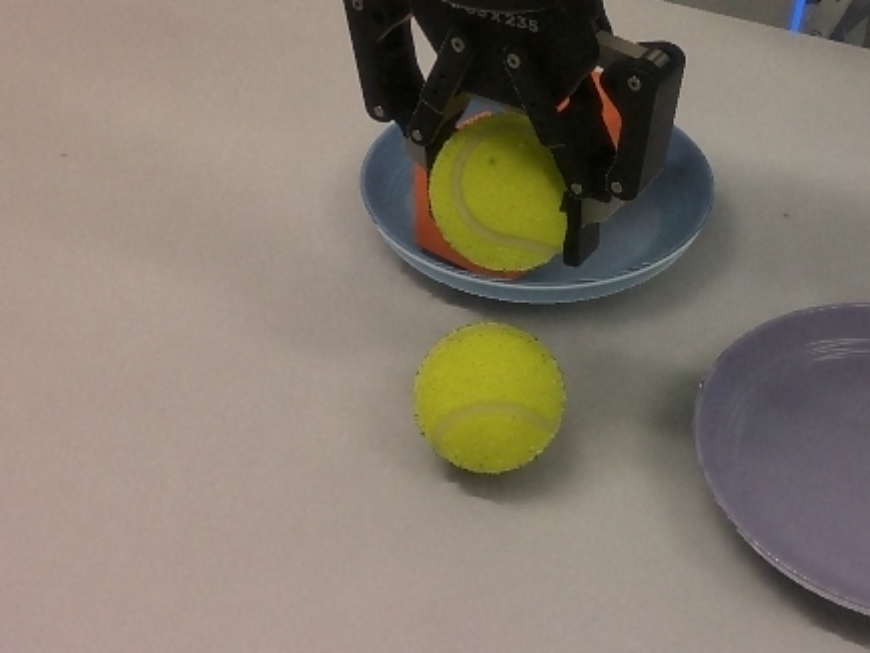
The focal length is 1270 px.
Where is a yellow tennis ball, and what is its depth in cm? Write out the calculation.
Pixel: (504, 161)
Edge pixels: (463, 128), (533, 268)
Span in the image = sqrt((533 - 463)^2 + (268 - 128)^2) = 157 px
Physical span: about 6.4 cm
Depth = focal length * physical span / span in the image = 1270 * 6.4 / 157 = 51.8 cm
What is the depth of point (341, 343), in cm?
64.7
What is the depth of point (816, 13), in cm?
118.3
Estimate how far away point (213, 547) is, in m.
0.543
